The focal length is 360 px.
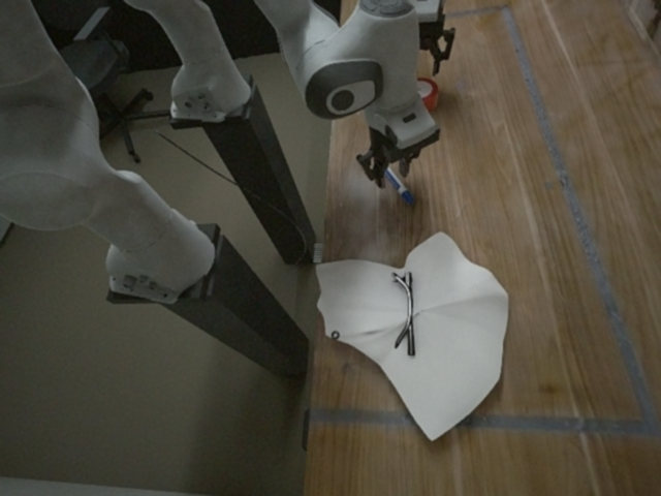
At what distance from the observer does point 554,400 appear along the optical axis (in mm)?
539

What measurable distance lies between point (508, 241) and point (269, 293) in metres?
0.658

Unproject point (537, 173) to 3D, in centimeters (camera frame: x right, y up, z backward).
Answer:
(41.7, 15.1, -73.4)

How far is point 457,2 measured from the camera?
3.469ft

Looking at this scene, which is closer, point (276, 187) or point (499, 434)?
point (499, 434)

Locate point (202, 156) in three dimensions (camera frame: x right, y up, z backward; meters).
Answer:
(-0.768, 0.550, -2.192)

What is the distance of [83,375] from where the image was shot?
5.345ft

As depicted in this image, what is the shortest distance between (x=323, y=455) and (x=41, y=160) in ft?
1.746

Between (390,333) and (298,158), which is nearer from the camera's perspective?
(390,333)

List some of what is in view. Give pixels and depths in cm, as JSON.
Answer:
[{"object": "black glasses", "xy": [406, 278], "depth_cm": 62.6}, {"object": "white cloth", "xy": [467, 318], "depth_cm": 58.9}]

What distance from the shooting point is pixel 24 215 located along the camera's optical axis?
395 mm

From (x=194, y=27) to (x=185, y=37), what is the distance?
0.103 ft

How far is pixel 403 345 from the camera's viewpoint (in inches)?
22.64

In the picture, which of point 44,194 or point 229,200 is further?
point 229,200

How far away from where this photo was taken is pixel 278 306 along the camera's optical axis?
1.145 meters

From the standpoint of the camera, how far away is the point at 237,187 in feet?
6.642

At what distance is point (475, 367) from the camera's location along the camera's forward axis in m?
0.543

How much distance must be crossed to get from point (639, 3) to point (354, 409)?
114.5 cm
